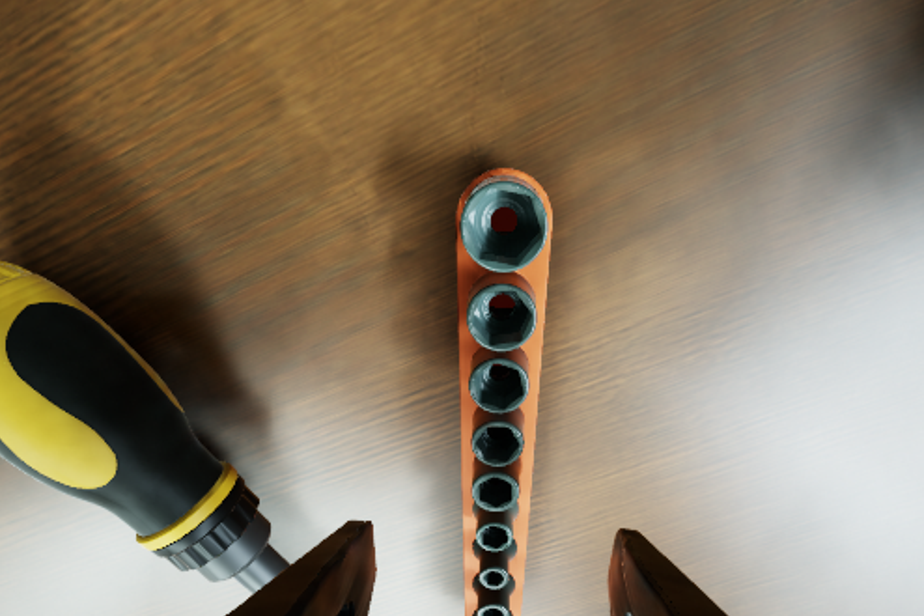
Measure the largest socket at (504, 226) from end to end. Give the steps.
Real size ≈ 1.6 cm
Edge pixels: (504, 175), (504, 272)
Apparent size = 272 - 175 = 97 px
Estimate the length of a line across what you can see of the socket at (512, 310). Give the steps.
Real size ≈ 1.3 cm
Edge pixels: (466, 310), (537, 310)
Apparent size = 537 - 466 = 71 px
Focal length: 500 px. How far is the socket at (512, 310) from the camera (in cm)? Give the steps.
Depth = focal length · real size / apparent size = 500 · 1.3 / 71 = 9.2 cm
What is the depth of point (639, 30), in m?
0.093
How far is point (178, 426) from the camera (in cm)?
11.3
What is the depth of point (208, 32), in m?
0.094
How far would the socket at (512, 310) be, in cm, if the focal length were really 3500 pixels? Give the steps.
Depth = focal length · real size / apparent size = 3500 · 1.3 / 71 = 64.1 cm
